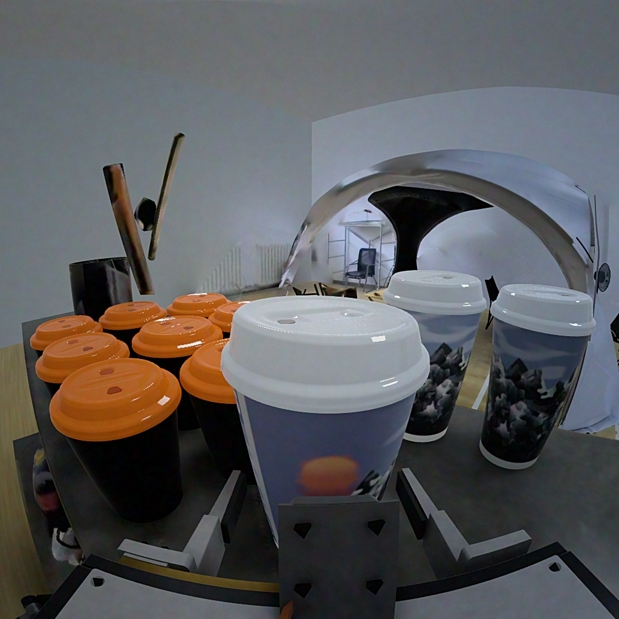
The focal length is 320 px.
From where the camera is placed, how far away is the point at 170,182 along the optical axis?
354 millimetres

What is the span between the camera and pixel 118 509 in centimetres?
15.5

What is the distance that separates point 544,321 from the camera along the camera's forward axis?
6.68 inches

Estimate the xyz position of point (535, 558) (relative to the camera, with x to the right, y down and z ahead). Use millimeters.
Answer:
(69, 76, 58)

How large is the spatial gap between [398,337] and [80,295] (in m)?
0.560

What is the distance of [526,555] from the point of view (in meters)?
0.060

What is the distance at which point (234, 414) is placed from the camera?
185 millimetres

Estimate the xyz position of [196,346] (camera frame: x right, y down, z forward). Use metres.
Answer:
(-0.095, 0.031, 0.254)

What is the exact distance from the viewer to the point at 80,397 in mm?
140

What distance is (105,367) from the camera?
181mm

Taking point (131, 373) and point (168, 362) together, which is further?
point (168, 362)

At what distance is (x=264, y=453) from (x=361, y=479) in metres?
0.041

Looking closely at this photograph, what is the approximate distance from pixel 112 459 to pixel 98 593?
0.104 metres

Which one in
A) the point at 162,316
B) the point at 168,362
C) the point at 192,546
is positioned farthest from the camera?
the point at 162,316

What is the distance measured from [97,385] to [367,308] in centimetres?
16.1

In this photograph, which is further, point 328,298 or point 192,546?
point 328,298

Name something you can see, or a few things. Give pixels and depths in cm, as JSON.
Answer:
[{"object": "cup", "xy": [534, 371], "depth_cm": 18.1}, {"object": "dark utensil holder", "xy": [92, 288], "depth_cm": 46.0}]

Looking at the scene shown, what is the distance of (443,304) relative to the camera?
0.712 feet
